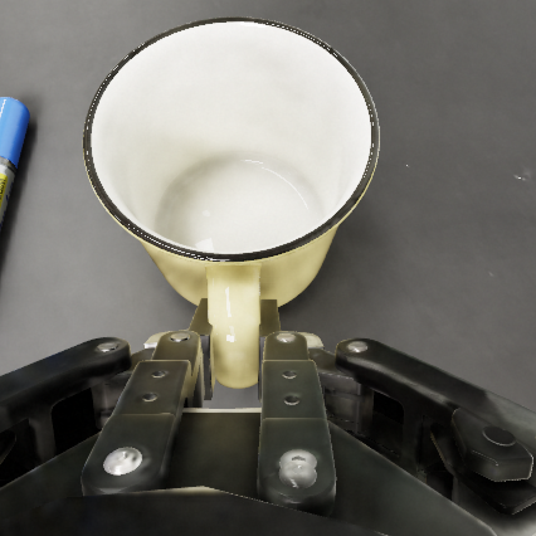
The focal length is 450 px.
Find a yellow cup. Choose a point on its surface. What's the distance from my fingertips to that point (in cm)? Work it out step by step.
Where the fingertips would meet: at (239, 324), depth ≈ 16.8 cm
Yellow cup: at (205, 184), depth ≈ 22.8 cm
Forward = object depth - fingertip depth = 22.8 - 16.8 = 6.0 cm
Right of the fingertips ≈ -1.9 cm
Down from the fingertips ≈ -6.4 cm
Straight-line distance = √(forward² + right² + down²) = √(6.0² + (-1.9)² + (-6.4)²) = 9.0 cm
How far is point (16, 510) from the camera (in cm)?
6.6
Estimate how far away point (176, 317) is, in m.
0.21
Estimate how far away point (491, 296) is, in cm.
21.9
